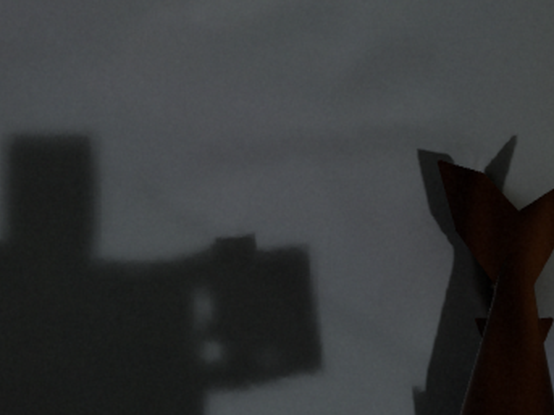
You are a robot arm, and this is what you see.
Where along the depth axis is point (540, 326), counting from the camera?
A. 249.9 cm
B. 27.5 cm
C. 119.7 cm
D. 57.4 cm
B. 27.5 cm
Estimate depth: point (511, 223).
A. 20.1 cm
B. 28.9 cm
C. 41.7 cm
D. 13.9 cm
B. 28.9 cm
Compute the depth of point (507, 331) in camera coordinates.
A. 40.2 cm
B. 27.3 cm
B. 27.3 cm
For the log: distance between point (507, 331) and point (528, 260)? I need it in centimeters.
2.4 cm.
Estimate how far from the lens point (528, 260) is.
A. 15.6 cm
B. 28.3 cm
B. 28.3 cm
